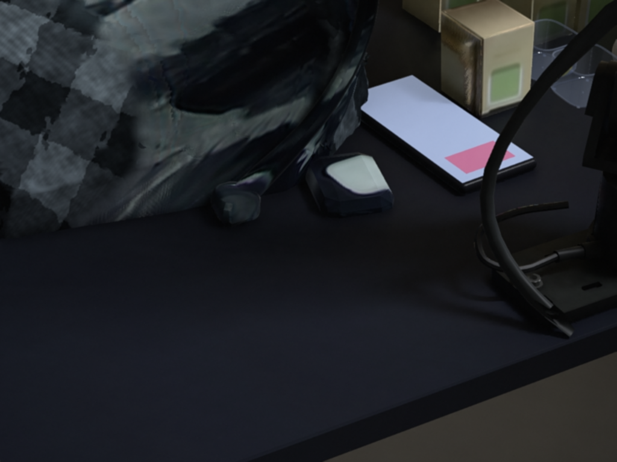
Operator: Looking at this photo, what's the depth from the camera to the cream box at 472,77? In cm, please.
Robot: 125.0
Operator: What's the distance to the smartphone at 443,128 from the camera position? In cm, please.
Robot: 122.6
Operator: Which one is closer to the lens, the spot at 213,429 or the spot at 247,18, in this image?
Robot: spot at 213,429
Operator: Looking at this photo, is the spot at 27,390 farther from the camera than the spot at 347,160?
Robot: no
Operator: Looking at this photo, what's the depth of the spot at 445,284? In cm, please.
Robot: 107.5
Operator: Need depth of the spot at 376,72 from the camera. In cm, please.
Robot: 131.6
